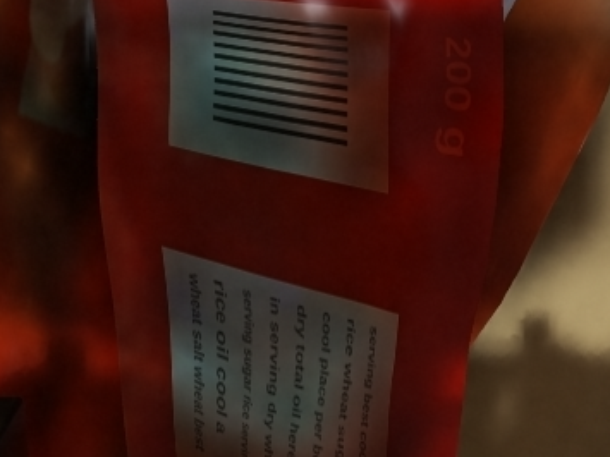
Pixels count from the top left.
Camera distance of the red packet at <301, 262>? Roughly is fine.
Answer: Estimated at 8 inches.
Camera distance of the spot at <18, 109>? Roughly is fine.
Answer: Estimated at 9 inches.
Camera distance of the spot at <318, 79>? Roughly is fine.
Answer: Estimated at 8 inches.
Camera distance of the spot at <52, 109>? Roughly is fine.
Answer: Estimated at 9 inches.
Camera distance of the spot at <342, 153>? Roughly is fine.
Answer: Estimated at 8 inches.
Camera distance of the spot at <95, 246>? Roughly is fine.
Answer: Estimated at 9 inches.
